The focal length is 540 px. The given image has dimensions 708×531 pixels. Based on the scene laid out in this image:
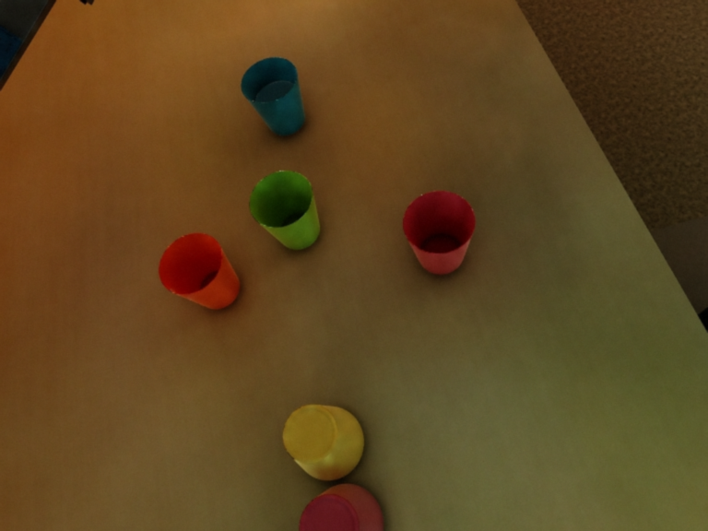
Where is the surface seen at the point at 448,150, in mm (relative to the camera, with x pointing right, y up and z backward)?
(123, 149, -698)

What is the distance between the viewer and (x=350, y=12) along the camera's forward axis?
830 millimetres

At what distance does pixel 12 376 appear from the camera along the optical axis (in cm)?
67.7

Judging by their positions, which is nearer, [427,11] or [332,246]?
[332,246]

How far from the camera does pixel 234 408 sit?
61.0 cm

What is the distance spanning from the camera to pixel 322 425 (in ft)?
1.649

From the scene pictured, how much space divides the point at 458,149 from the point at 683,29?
135.8 cm

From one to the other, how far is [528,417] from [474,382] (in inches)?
2.51

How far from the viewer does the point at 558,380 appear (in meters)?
0.561

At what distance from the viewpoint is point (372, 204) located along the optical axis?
686 millimetres

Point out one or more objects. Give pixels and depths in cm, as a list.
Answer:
- pinkish-red plastic cup (448, 216): 61.5 cm
- blue plastic cup (279, 76): 73.1 cm
- orange-red plastic cup (207, 282): 67.9 cm
- green plastic cup (295, 205): 68.2 cm
- yellow plastic cup (334, 450): 49.4 cm

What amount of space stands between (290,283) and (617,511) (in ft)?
1.369

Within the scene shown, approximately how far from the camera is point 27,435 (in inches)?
25.24

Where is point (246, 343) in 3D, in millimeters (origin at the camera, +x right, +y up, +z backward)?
(-128, -93, -639)

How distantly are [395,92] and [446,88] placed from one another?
71 mm

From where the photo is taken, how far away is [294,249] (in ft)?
2.214

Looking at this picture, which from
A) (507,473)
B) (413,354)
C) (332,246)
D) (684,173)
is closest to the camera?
(507,473)

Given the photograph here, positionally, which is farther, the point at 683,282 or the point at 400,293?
the point at 683,282
